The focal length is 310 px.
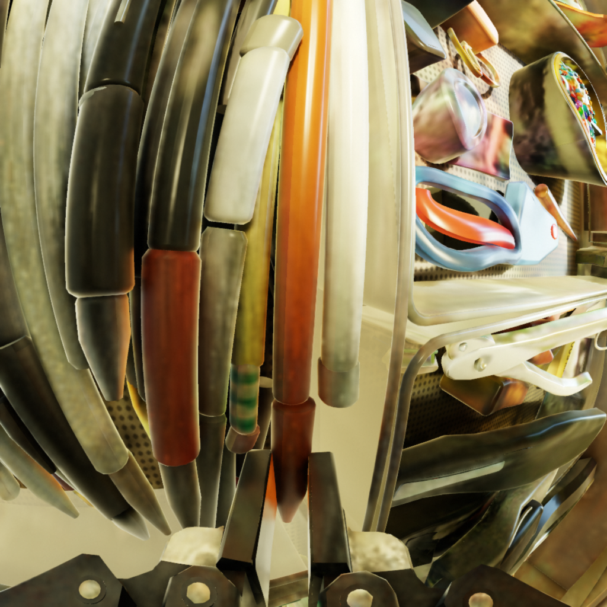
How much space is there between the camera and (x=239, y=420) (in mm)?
63

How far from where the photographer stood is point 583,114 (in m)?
0.100

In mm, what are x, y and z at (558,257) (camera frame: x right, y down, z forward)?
(176, -32, 165)

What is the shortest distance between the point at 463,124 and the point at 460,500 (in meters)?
0.174

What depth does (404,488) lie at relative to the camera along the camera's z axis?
0.325 ft

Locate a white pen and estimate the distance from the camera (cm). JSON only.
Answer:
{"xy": [351, 13], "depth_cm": 4.5}

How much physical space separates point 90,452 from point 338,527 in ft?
0.167

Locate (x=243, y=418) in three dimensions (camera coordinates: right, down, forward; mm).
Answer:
(-13, 24, 63)

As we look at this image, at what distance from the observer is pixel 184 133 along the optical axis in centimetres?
4.2

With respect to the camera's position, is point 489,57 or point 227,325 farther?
point 489,57

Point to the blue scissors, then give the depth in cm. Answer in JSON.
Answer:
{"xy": [514, 234], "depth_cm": 9.5}

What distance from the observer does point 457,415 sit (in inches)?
5.70

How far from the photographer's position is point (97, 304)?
0.038 m

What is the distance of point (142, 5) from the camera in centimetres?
3.3

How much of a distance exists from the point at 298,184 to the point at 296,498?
0.079m

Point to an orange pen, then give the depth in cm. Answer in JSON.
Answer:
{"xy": [299, 321], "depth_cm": 6.1}

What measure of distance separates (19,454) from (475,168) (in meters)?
0.193

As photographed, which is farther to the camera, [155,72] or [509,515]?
[509,515]

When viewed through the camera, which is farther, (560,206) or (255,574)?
(560,206)

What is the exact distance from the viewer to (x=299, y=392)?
0.067 meters
